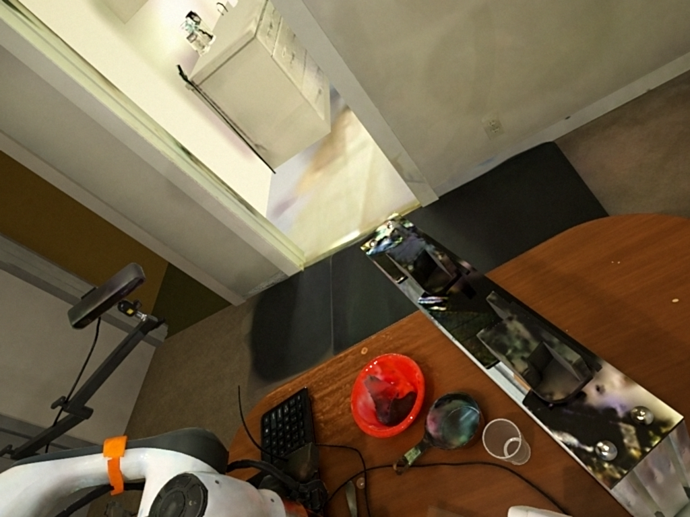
Operator: Which is the more distant of the red bowl @ (405, 367) and the clear cup @ (497, 431)?
Robot: red bowl
Operator: Answer this for the image: the spot at pixel (651, 409) closer to the camera than the spot at pixel (515, 201)?
Robot: Yes
Operator: Is the spot at pixel (558, 169) less than 4.1 m out from the lens?
Robot: Yes
Operator: How far is the spot at pixel (454, 222) from where the picture was taken, in meters? Digits only.
Robot: 2.02
Operator: What's the distance from my viewpoint to the spot at pixel (368, 500), in meters? Digits only.
Robot: 0.70
Operator: Does the spot at pixel (676, 209) or the spot at pixel (614, 152) sit farther from the camera?
Robot: spot at pixel (614, 152)
Operator: Taking depth into account, what's the distance between the clear cup @ (497, 431) and the spot at pixel (558, 169), in meters? Digits only.
Robot: 1.54
